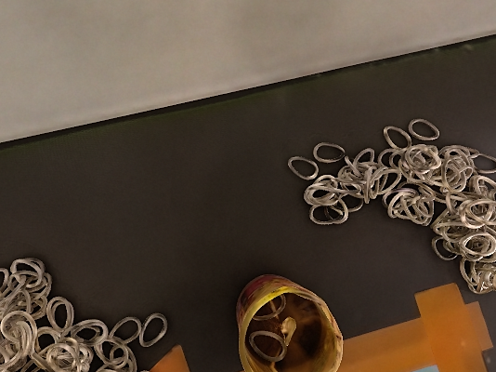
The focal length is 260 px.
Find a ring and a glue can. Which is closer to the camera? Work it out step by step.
Ring: at (495, 285), depth ≈ 21.2 cm
Glue can: at (308, 363), depth ≈ 18.8 cm
Compare the depths: 18.8 < 21.2
Answer: glue can
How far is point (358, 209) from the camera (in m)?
0.24
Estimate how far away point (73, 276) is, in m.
0.23
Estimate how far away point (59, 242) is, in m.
0.24
